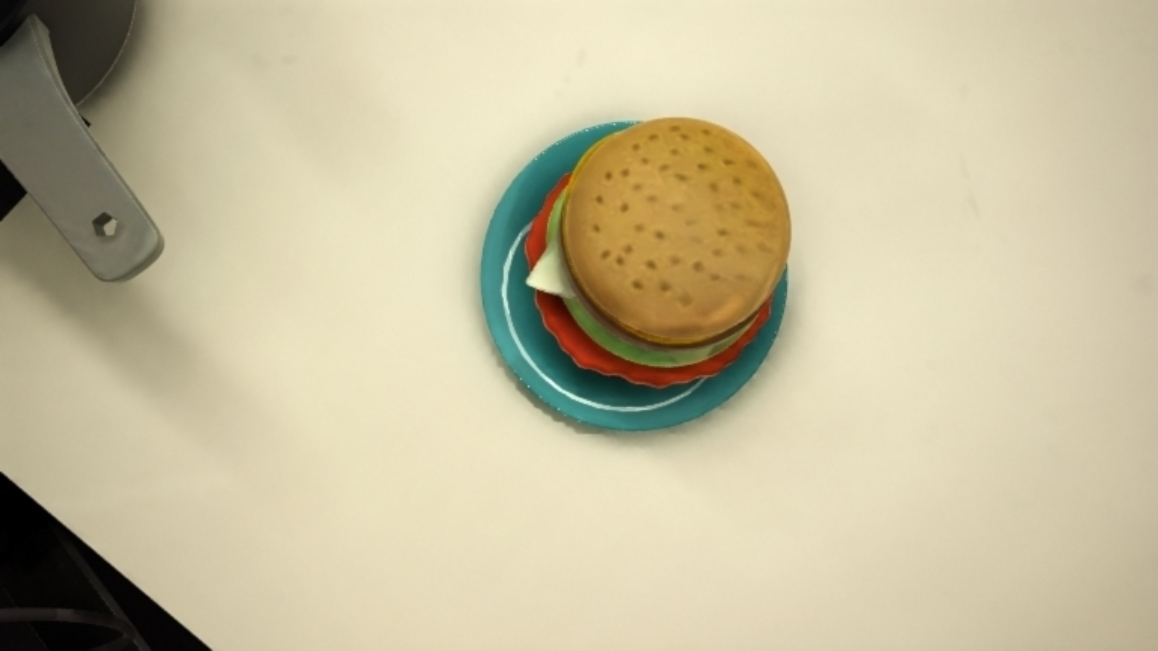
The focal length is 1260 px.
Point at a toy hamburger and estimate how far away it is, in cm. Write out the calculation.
Location: (665, 214)
Endpoints: (598, 147), (758, 307)
Apparent size = √((758 - 598)² + (307 - 147)²) = 226 px
Real size ≈ 6.6 cm
Distance = focal length · real size / apparent size = 1260 · 6.6 / 226 = 36.8 cm
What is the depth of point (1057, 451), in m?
0.423
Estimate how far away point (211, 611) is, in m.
0.413
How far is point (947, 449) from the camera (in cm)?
42.2
